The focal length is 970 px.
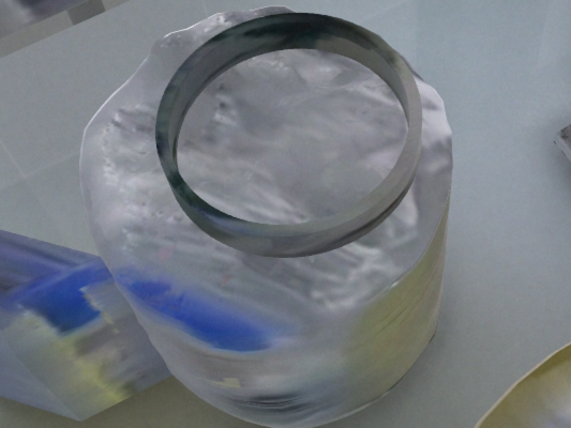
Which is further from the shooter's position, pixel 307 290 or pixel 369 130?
pixel 369 130

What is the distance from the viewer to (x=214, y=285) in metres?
0.306

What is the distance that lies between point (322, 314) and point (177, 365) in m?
0.087

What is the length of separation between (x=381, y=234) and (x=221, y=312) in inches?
2.20

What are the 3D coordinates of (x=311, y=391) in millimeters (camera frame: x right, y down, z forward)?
(9, 64, 354)

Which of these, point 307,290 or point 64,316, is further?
point 64,316

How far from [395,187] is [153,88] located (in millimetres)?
105

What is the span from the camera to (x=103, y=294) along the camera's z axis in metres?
0.332

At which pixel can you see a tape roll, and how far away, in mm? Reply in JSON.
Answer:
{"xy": [213, 222], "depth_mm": 294}

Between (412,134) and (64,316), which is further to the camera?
(64,316)

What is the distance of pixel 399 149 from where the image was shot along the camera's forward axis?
1.061 feet

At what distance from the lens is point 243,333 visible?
0.304 meters

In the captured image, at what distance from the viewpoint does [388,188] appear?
29.3 centimetres

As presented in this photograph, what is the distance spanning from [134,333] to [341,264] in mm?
101

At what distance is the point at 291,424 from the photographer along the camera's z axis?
38.8cm

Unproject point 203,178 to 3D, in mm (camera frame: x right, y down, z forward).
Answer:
(-27, -12, 325)

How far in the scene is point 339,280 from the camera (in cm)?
30.0

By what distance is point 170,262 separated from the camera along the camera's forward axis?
0.310 meters
